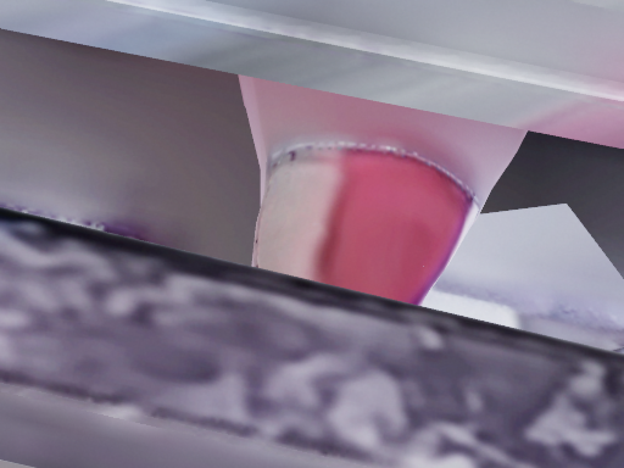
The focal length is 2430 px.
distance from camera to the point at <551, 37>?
61.4 cm
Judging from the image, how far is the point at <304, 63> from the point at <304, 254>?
5.3 cm
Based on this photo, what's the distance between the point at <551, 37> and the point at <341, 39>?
5.3 cm
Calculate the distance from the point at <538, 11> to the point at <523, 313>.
13.1 cm
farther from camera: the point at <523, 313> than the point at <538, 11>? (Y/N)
Y
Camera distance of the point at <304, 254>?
64.4 cm
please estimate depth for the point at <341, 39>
61.6 cm
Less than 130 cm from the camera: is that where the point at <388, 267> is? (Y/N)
Y
